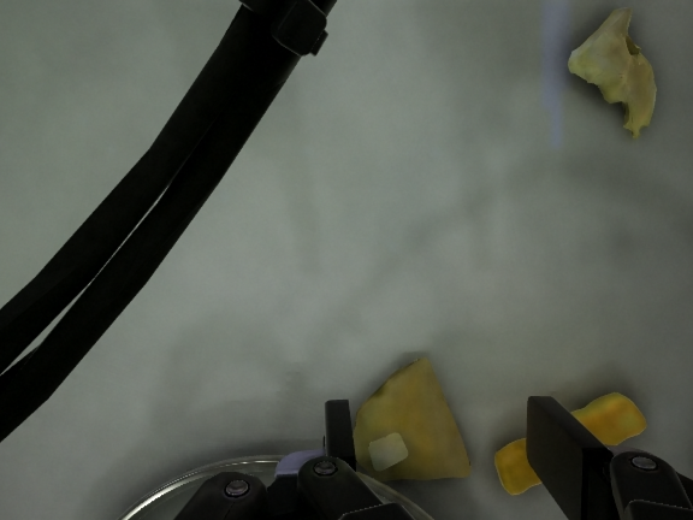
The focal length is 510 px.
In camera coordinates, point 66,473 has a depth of nineteen centimetres.
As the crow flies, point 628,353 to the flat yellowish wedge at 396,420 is nine centimetres.
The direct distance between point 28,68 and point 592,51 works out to nineteen centimetres.
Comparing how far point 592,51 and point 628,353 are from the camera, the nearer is point 592,51.
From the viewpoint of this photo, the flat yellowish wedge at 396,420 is nineteen centimetres away.
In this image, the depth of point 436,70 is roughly eighteen centimetres.
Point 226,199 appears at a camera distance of eighteen centimetres.
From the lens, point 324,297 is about nineteen centimetres away.
